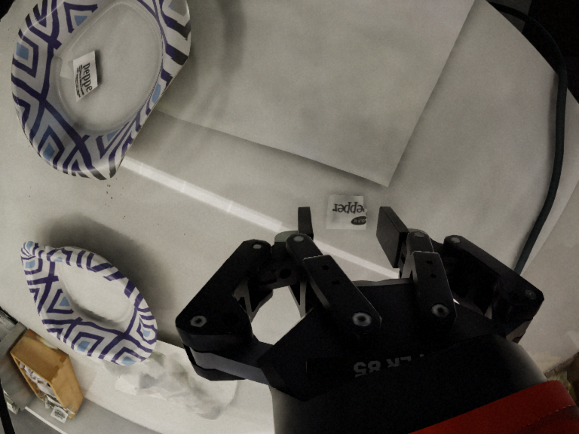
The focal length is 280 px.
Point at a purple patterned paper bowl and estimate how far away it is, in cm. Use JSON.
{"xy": [71, 282], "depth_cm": 22.4}
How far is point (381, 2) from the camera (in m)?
0.126
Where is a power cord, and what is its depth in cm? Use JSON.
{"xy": [552, 187], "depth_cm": 16.3}
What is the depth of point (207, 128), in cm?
16.6
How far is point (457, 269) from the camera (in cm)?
12.4
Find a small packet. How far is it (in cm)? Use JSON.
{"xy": [88, 81], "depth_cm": 14.1}
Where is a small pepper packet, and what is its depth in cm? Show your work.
Position in the image: (348, 206)
Endpoints: (327, 211), (365, 212)
Span in the image = sqrt((365 - 327)^2 + (212 - 211)^2) = 38 px
Actual span ≈ 2.6 cm
Distance = focal length * actual span / span in the image = 280 * 2.6 / 38 = 19.2 cm
